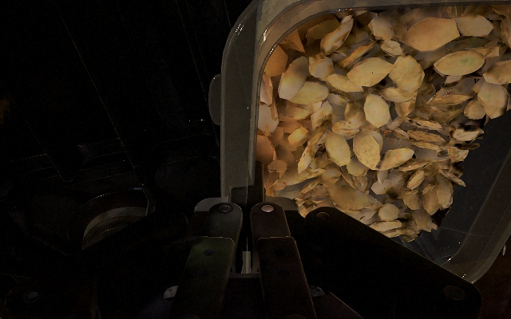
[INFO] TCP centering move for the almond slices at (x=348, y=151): right 1.8 inches, up 0.3 inches
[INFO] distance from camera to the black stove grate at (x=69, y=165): 13.5 inches
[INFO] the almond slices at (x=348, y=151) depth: 8.6 inches
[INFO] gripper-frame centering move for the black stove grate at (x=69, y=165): left 5.1 inches, down 2.1 inches
